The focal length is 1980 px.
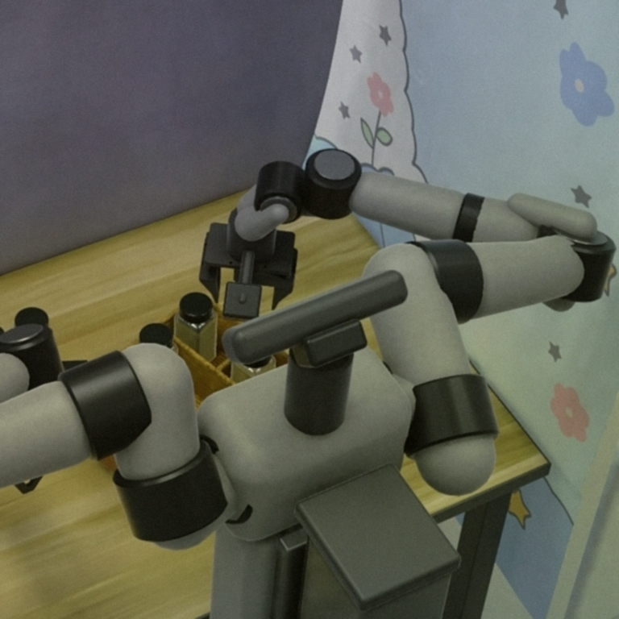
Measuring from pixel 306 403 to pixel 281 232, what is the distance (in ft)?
1.795

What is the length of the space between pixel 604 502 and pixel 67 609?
2.253 feet

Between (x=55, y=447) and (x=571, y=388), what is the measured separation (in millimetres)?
852

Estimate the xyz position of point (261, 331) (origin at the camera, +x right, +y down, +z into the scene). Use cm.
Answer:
(-4.3, 2.0, 175.6)

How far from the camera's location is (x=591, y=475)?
3.434 meters

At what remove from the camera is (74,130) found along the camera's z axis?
253.6cm

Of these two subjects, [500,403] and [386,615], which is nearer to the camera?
[386,615]

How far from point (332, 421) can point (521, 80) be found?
2.061ft

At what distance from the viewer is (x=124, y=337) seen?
8.495ft

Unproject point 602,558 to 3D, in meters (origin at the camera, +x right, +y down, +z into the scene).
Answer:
(0.492, 0.419, 3.320)

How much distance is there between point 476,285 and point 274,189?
12.77 inches

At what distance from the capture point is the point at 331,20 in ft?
8.674

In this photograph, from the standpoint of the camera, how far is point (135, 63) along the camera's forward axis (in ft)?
8.224

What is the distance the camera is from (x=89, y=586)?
233.4cm

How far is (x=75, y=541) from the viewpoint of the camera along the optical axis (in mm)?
2375

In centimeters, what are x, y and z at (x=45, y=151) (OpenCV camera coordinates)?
(-33.8, -20.3, 253.4)

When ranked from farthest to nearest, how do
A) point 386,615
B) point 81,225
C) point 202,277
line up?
point 81,225
point 202,277
point 386,615

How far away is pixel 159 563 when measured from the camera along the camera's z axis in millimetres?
2362

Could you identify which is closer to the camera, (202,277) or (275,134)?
(202,277)

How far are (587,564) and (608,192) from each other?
22.90 inches

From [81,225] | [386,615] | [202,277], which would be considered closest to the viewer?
[386,615]

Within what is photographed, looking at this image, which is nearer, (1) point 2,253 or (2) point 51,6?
(2) point 51,6

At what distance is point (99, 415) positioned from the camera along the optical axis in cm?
177.4
